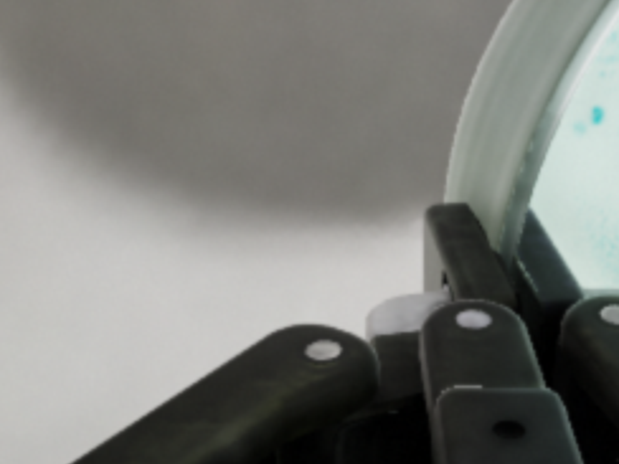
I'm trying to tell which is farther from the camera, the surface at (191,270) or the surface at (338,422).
the surface at (191,270)
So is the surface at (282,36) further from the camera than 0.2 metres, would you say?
yes
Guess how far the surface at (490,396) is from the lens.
0.105 metres
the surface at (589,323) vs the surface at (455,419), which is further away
the surface at (589,323)
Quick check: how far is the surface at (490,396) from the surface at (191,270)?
0.190 metres
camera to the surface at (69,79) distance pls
0.261 metres
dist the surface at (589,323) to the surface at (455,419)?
0.034 metres
